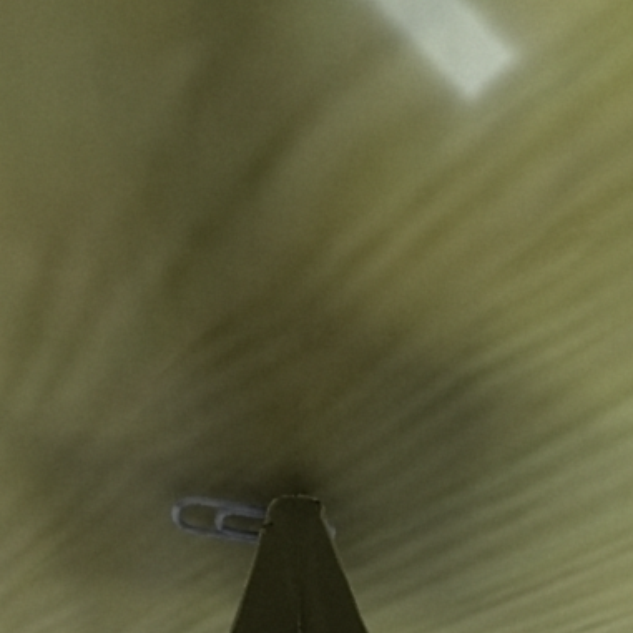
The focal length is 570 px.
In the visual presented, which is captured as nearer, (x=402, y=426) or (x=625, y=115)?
(x=625, y=115)

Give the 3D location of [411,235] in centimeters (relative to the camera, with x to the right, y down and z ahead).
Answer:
(1.2, -1.1, 7.5)

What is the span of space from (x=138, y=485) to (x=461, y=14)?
87mm

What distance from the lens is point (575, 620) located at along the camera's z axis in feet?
0.40

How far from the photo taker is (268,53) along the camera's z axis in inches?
2.41

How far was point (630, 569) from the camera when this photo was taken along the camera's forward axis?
114 millimetres

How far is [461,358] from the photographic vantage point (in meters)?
0.09

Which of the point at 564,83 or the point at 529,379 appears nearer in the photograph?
the point at 564,83

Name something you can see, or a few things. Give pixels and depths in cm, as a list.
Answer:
- white paper clip (245,535): 10.4 cm

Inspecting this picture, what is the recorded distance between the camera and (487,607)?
4.74 inches

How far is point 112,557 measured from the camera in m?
0.11

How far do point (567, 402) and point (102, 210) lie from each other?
73 mm

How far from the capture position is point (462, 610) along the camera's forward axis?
0.12 m

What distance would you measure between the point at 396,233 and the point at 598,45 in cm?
3.0

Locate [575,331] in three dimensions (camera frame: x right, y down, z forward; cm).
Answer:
(3.5, 0.1, 8.4)

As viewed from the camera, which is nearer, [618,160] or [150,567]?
[618,160]

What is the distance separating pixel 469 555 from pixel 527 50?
0.09 metres

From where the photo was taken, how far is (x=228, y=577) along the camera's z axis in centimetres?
11.5
